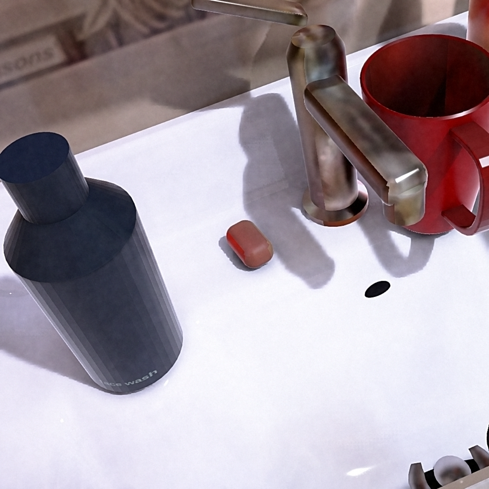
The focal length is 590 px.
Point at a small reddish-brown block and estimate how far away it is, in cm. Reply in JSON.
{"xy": [249, 240], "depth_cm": 38.1}
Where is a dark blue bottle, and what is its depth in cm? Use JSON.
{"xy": [121, 309], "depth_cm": 27.8}
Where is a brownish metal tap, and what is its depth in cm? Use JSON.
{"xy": [345, 134], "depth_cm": 29.9}
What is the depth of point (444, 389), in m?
0.411
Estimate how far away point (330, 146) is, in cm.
36.0
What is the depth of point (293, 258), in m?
0.388
